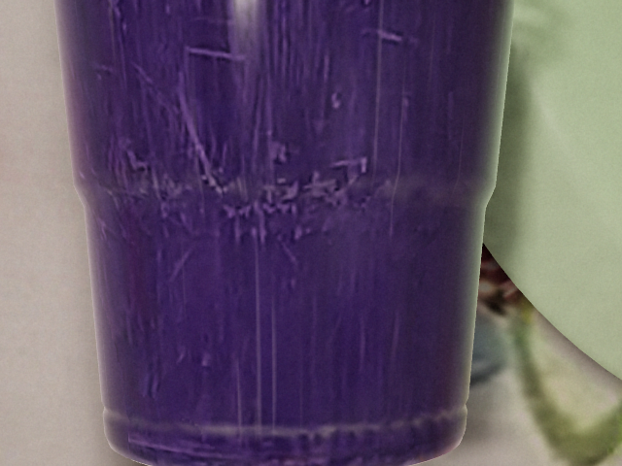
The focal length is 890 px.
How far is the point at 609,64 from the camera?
16.3 cm

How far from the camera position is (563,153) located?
15.9 cm

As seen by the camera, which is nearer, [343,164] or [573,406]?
[343,164]

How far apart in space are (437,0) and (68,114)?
2.00 inches

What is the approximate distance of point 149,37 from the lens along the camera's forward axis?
0.10 metres

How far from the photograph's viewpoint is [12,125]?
15.4 centimetres

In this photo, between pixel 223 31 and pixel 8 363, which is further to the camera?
pixel 8 363

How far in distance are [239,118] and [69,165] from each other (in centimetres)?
6.4

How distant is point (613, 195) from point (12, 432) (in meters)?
0.11

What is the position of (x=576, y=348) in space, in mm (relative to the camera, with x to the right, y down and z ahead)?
(53, 23, 176)

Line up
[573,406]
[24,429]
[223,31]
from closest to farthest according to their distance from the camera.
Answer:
[223,31], [24,429], [573,406]

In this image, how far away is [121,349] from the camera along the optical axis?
11.3 centimetres

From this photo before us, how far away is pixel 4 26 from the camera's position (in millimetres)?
157

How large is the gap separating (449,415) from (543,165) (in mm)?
62

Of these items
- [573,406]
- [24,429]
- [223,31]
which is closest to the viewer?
[223,31]

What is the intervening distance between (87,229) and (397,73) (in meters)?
0.05

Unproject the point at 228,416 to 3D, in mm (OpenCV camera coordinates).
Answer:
(-10, 22, 105)

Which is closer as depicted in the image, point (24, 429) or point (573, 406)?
point (24, 429)

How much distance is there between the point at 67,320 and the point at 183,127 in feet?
0.20

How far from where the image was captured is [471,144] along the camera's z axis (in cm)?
11.2

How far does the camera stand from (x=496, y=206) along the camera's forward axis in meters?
0.17

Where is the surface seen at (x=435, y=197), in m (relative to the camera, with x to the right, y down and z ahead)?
(0.015, -0.004, 0.109)

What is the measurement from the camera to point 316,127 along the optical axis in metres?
0.10
